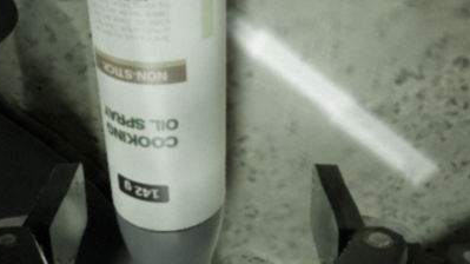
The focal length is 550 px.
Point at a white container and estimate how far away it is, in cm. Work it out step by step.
Location: (169, 118)
Edges: (99, 94), (226, 94)
Size in the image = 226 - 99 = 127 px
True size ≈ 5.0 cm
Distance = focal length * true size / size in the image = 550 * 5.0 / 127 = 21.7 cm
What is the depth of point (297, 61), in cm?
24.3
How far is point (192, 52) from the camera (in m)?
0.199
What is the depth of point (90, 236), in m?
0.262
